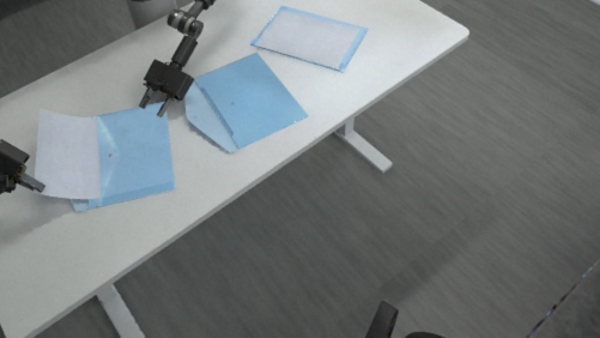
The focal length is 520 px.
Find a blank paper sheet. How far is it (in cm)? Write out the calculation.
Location: (71, 142)
Edges: (37, 152), (99, 156)
Size in pixels = √((99 − 37)² + (156 − 152)²) = 62 px
True size ≈ 16.5 cm
Distance from the camera = focal length × true size ÷ size in pixels = 520 × 16.5 ÷ 62 = 138.4 cm
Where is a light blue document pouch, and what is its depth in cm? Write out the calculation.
Location: (241, 90)
Edges: (193, 124), (282, 83)
Size in pixels = √((282 − 193)² + (124 − 83)²) = 98 px
True size ≈ 31.3 cm
Distance from the camera = focal length × true size ÷ size in pixels = 520 × 31.3 ÷ 98 = 166.1 cm
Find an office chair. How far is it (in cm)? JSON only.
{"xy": [383, 326], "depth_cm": 126.0}
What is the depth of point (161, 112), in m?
1.58
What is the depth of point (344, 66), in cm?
168.9
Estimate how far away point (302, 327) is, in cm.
192.1
